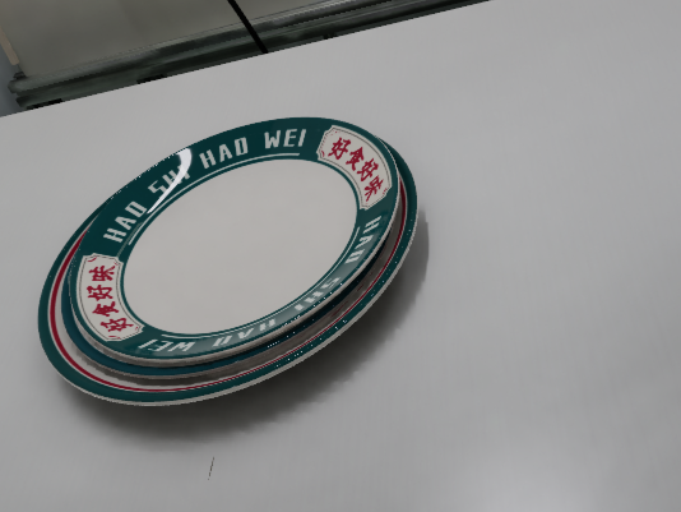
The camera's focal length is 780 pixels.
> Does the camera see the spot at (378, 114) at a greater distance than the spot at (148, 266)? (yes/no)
Yes
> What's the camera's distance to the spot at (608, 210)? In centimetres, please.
It's about 37.3 cm away.
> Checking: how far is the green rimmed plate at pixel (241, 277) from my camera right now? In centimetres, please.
Looks like 39.0 cm.
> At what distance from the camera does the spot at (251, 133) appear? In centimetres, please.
About 46.4 cm.
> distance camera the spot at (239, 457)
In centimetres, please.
I'd estimate 32.6 cm.
